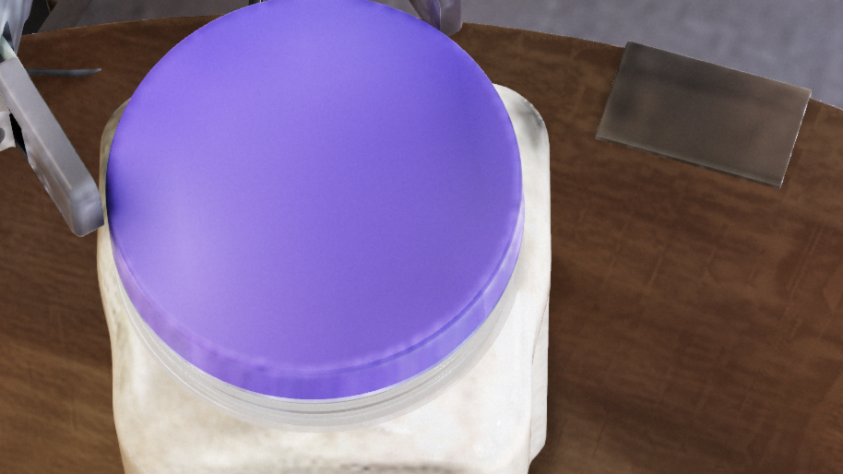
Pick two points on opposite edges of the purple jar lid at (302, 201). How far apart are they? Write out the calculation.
Physical size ≈ 9.1 cm
Endpoints: (106, 201), (524, 201)
Size in pixels = 524 − 106 = 418 px
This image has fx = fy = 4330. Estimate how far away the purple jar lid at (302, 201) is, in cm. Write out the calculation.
Distance from the camera = focal length × physical size ÷ size in pixels = 4330 × 9.1 ÷ 418 = 94.3 cm
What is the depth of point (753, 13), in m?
1.95
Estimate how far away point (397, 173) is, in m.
0.94
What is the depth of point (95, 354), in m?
1.11
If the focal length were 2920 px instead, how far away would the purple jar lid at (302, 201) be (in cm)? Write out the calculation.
Distance from the camera = focal length × physical size ÷ size in pixels = 2920 × 9.1 ÷ 418 = 63.6 cm
